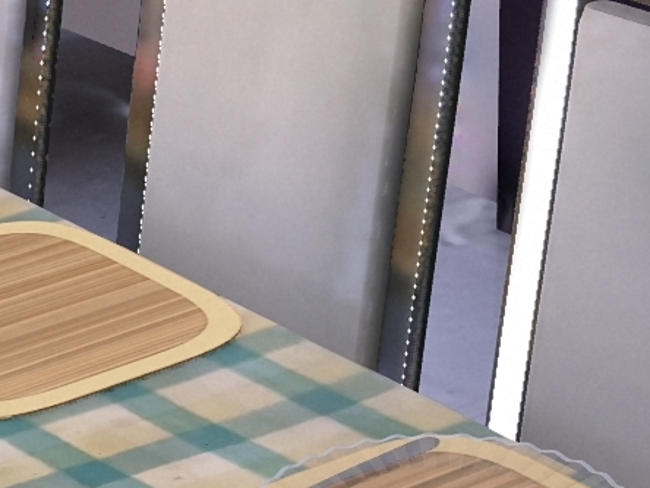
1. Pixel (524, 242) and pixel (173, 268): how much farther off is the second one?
about 0.30 m
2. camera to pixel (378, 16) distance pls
about 1.90 m
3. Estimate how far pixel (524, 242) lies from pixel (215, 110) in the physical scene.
about 0.33 m
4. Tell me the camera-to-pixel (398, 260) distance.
about 1.92 m
